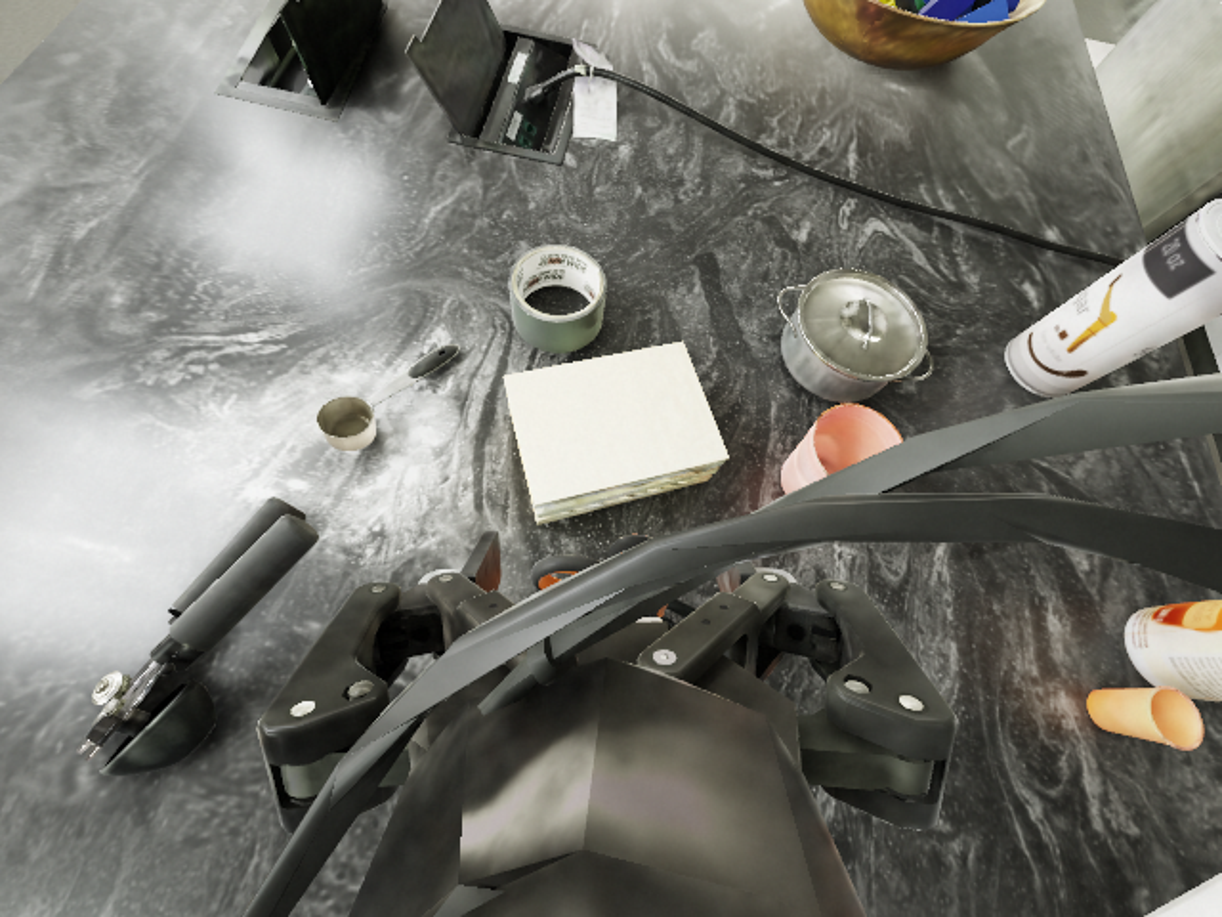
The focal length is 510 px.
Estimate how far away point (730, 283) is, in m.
0.538
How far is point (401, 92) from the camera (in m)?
0.593
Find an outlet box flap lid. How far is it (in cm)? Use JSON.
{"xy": [470, 54], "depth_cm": 59.4}
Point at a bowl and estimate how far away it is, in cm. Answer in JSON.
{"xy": [869, 44], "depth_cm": 65.2}
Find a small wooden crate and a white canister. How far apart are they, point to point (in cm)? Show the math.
Small wooden crate: at (594, 405), depth ≈ 40.4 cm
White canister: at (1116, 327), depth ≈ 43.6 cm
Gap in the image plane ≈ 45.3 cm
Depth gap = 43.6 − 40.4 = 3.2 cm
Total distance = √(gap in the image plane² + depth gap²) = √(45.3² + 3.2²) = 45.4 cm
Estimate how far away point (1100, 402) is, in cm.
4.6
